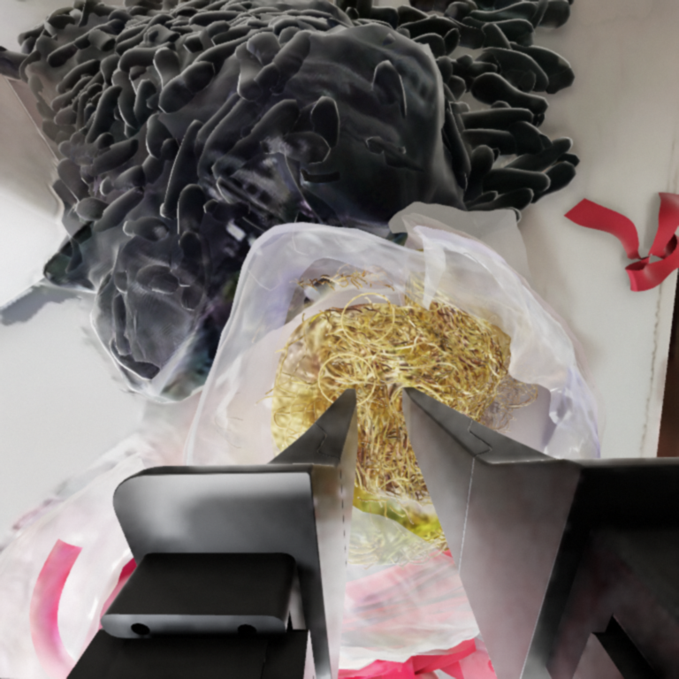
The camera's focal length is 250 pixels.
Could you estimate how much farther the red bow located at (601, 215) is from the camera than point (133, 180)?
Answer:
Approximately 1.3 inches
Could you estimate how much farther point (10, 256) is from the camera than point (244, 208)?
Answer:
Approximately 1.4 inches
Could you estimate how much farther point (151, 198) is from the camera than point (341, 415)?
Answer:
Approximately 3.5 inches
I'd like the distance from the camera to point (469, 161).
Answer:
Approximately 8.0 inches
